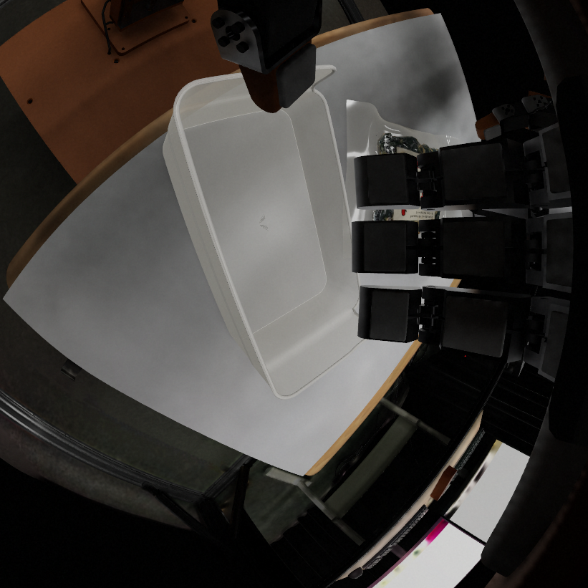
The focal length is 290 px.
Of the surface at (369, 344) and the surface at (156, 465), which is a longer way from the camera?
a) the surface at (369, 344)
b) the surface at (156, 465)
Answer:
b
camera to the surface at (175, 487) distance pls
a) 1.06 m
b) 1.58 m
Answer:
a
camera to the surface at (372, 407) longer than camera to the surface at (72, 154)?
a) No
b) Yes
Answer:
b
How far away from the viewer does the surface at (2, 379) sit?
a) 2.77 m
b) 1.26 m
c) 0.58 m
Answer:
c
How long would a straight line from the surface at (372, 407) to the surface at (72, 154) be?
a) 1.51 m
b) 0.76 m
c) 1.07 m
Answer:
b
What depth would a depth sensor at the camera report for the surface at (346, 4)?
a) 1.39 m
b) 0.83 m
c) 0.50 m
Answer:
b
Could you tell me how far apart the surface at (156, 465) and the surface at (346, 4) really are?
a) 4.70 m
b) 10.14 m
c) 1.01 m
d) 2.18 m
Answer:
d
